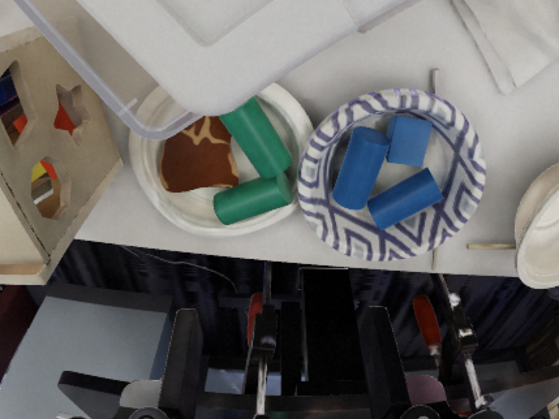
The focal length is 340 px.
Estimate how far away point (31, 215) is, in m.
0.166
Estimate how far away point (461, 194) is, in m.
0.248
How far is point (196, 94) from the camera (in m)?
0.118
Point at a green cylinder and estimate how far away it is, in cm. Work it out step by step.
Position in the image: (235, 202)
Edges: (213, 210), (290, 185)
Size in the image = sqrt((290 - 213)^2 + (210 - 185)^2) = 81 px
Real size ≈ 6.6 cm
Depth = focal length * real size / size in the image = 340 * 6.6 / 81 = 27.7 cm
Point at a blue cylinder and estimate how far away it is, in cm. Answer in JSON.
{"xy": [372, 142], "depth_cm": 22.7}
